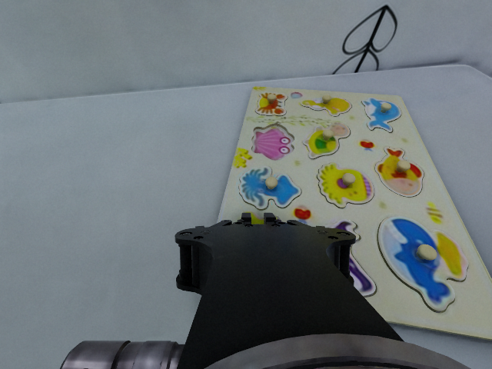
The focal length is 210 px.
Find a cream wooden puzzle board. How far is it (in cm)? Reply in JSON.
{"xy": [265, 144], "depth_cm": 26.0}
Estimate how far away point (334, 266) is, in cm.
7.0
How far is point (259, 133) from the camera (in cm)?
27.2
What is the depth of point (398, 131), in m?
0.265
